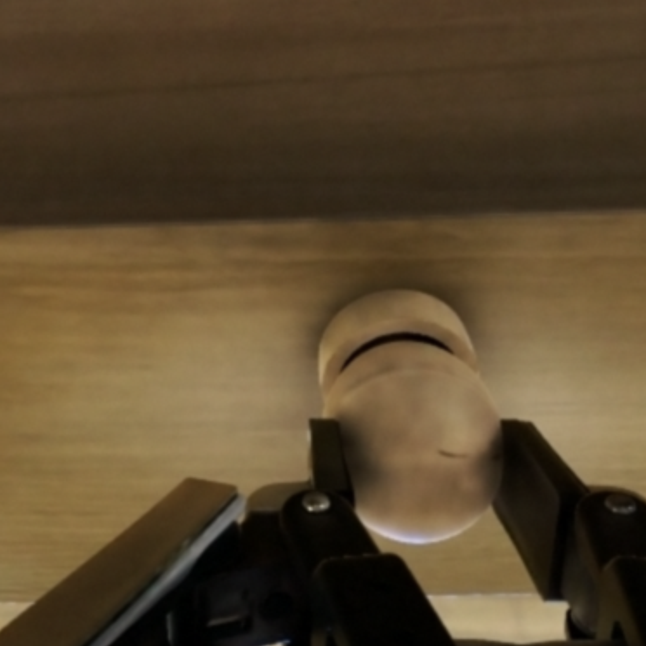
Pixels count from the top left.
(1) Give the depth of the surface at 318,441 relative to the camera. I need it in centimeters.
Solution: I'd say 14.9 cm.
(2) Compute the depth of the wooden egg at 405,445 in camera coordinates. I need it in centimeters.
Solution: I'd estimate 14.9 cm.
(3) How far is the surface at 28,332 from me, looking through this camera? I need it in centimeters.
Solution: The camera is 19.6 cm from the surface at 28,332.
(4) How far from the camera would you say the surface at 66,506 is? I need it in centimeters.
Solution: Approximately 23.1 cm.
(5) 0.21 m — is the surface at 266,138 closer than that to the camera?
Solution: Nope.
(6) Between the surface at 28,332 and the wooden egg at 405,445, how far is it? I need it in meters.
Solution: About 0.110 m, straight-line.
